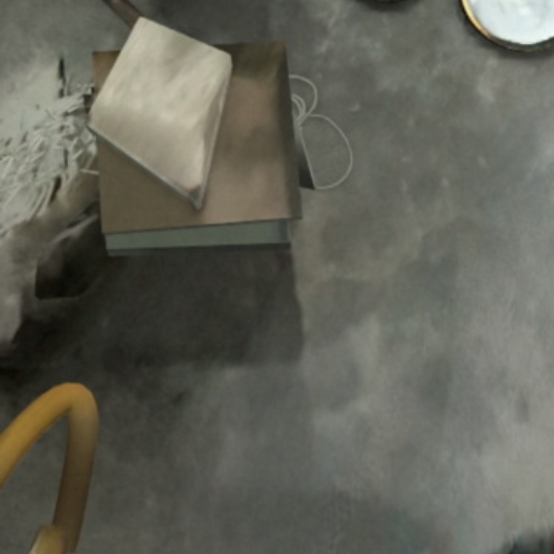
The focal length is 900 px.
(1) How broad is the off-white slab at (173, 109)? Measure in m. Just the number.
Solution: 0.23
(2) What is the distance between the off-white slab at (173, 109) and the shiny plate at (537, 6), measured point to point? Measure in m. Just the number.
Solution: 0.97
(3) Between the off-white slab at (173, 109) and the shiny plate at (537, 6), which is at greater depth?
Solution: shiny plate
